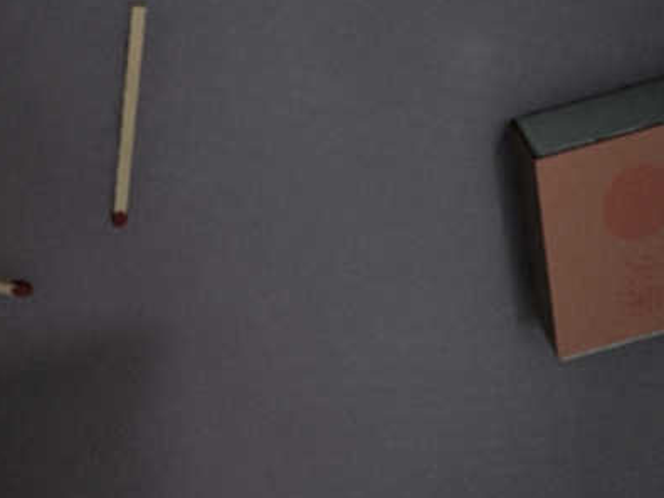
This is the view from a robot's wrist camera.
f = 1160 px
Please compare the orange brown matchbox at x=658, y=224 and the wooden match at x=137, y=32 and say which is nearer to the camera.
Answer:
Going with the wooden match.
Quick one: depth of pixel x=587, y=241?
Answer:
It's about 209 millimetres away.
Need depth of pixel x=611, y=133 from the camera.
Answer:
It's roughly 197 millimetres from the lens.
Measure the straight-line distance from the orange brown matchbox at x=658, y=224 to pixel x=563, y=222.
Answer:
Somewhere around 18 millimetres.
